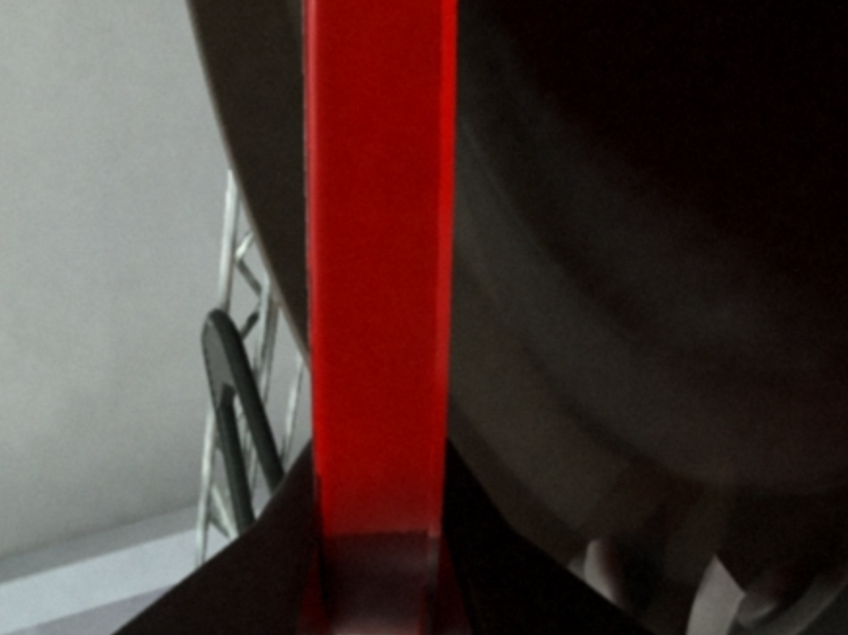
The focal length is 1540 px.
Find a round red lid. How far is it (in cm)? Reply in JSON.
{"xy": [404, 215], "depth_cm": 11.6}
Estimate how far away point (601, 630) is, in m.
0.126
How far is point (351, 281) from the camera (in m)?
0.119
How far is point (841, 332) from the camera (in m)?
0.206
